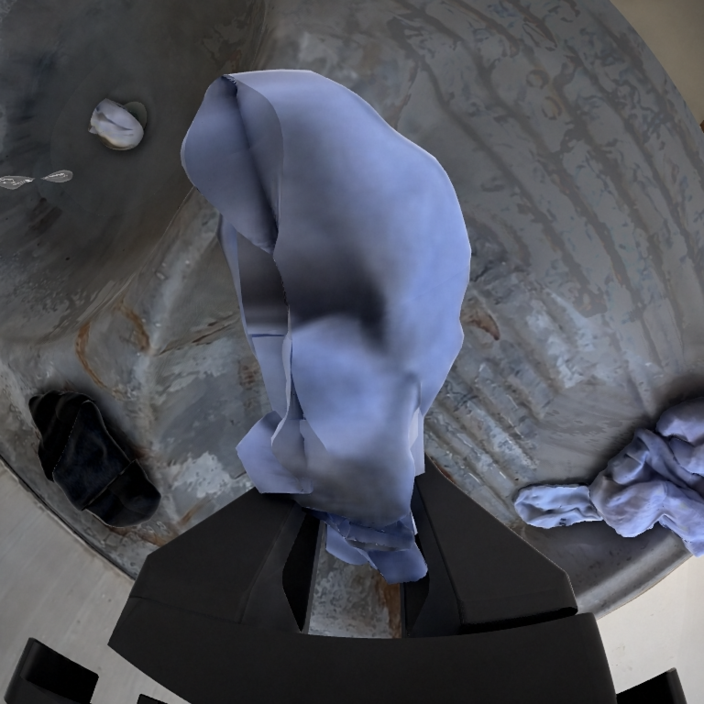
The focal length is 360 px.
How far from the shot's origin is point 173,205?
0.34 meters

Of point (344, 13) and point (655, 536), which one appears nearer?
point (344, 13)

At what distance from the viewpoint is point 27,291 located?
0.29m

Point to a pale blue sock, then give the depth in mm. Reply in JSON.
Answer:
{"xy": [383, 255], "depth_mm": 44}

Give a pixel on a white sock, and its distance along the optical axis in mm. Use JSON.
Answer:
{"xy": [102, 116], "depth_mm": 314}

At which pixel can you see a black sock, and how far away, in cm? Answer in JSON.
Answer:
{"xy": [77, 479], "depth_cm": 23.8}

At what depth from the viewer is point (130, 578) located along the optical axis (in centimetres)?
27.0

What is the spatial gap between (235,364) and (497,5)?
35.9cm

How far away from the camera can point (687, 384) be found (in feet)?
0.72

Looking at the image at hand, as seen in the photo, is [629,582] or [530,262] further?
[629,582]

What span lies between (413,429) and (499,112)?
214 millimetres

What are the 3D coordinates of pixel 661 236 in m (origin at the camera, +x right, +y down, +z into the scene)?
(0.210, -0.078, 0.172)

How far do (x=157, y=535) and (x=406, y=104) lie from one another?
42.3 centimetres

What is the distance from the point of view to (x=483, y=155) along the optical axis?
203 millimetres

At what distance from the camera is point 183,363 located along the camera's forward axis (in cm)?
26.8

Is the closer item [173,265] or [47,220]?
[173,265]

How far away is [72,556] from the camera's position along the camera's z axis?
236 millimetres

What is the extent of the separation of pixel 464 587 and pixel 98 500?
12.58 inches

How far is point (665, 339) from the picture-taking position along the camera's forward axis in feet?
0.70

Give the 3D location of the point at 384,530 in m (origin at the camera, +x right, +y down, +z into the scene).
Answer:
(0.007, 0.039, 0.073)
